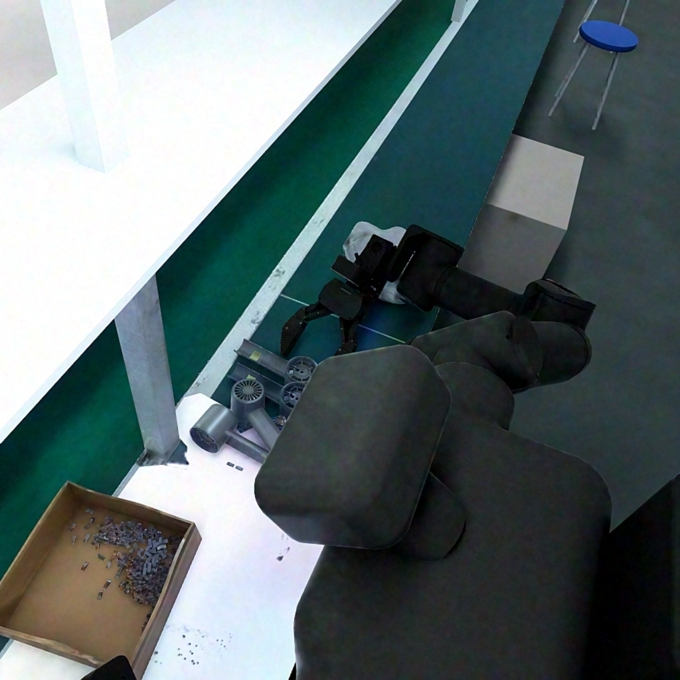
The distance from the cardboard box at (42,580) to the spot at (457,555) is seventy centimetres.
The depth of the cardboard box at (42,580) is ninety centimetres.
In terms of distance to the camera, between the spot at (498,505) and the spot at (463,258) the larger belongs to the spot at (463,258).
